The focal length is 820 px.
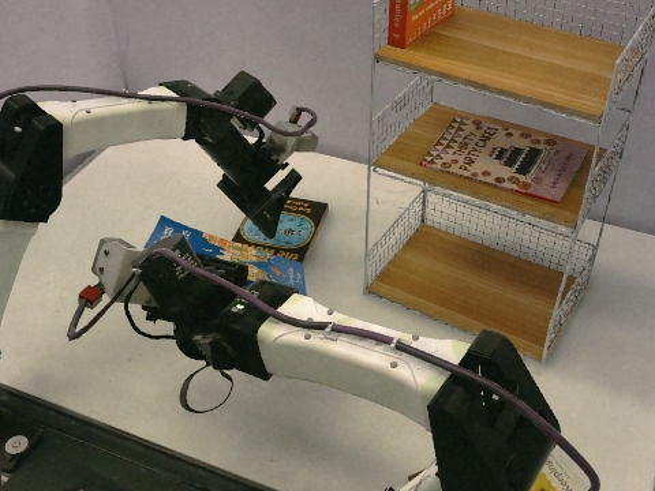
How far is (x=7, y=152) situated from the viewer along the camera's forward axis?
3.181 feet

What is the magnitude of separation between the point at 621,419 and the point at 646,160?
1.492 ft

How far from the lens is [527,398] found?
63.5 cm

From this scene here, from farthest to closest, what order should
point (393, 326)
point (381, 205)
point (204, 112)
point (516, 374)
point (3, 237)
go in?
point (381, 205) > point (393, 326) > point (204, 112) > point (3, 237) > point (516, 374)

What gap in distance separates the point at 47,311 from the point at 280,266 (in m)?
0.457

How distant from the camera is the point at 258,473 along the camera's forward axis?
1.056 meters

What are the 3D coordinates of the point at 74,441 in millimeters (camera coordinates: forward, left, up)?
(1105, 339, -262)

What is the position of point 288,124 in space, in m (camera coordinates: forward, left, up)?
(1.237, 0.059, 0.182)

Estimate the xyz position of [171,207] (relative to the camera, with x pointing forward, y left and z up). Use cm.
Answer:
(148.4, 28.2, 6.8)

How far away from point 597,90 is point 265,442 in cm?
61.5

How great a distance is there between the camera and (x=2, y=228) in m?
0.965

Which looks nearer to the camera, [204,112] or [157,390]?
[204,112]

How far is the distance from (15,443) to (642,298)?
3.087 feet

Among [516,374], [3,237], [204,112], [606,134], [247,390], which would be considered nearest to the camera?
[516,374]

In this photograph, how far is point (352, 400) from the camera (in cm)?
114.2

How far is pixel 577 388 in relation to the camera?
1.146 metres

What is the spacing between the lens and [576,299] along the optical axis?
49.79 inches

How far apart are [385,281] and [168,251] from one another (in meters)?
0.623

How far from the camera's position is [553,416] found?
653 millimetres

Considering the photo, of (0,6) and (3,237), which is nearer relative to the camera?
(3,237)

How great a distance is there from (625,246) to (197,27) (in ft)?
2.860

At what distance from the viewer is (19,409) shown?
3.815 feet

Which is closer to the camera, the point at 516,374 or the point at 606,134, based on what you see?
the point at 516,374
